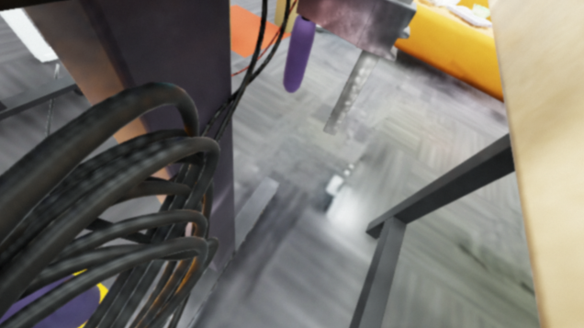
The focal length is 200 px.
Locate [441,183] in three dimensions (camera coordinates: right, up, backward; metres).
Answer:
(0.386, -0.050, -0.523)

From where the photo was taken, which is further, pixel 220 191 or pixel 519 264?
pixel 519 264

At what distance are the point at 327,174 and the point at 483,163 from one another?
0.579m

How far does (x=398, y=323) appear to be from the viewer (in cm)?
66.4

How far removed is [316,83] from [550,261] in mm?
1448

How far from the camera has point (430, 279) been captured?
768 mm

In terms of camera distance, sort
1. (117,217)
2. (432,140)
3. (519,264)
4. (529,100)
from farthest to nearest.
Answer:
(432,140), (519,264), (117,217), (529,100)

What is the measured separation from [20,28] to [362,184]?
1.624 metres

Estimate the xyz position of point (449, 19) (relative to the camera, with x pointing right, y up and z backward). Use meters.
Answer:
(1.160, 1.062, -1.494)

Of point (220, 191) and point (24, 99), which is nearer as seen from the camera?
point (220, 191)

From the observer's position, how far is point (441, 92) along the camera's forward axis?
167.9cm

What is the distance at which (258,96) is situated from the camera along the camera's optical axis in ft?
3.829

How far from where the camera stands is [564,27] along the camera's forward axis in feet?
0.259

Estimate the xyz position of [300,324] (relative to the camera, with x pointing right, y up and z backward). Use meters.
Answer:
(0.026, -0.483, -0.608)

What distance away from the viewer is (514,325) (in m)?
0.737

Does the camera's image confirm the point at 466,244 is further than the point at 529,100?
Yes

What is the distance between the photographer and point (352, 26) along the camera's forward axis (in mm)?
187

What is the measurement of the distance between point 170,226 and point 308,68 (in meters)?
1.544

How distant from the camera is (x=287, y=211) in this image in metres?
0.804

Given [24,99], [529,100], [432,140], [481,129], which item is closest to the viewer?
[529,100]

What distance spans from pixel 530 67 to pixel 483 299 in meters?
1.081

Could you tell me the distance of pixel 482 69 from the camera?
1.517 metres

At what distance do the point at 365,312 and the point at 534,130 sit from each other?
0.581m
